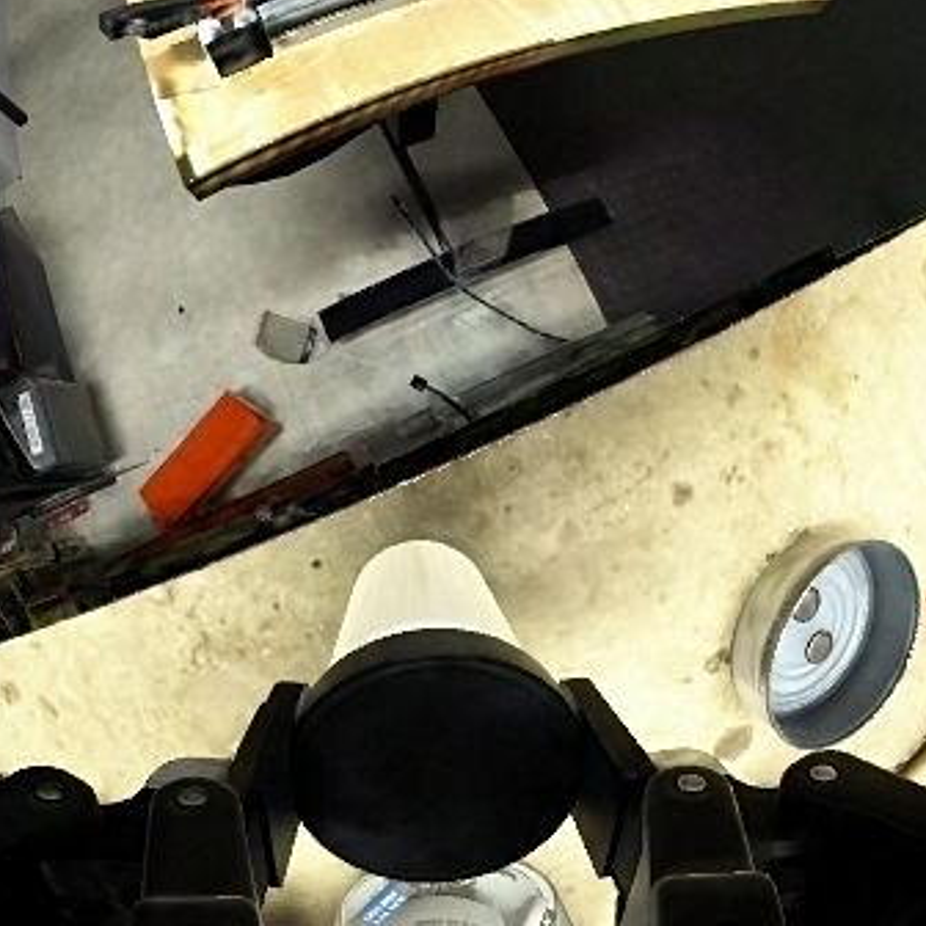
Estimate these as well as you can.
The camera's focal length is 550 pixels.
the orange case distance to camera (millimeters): 1016
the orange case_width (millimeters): 120
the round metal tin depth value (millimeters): 175
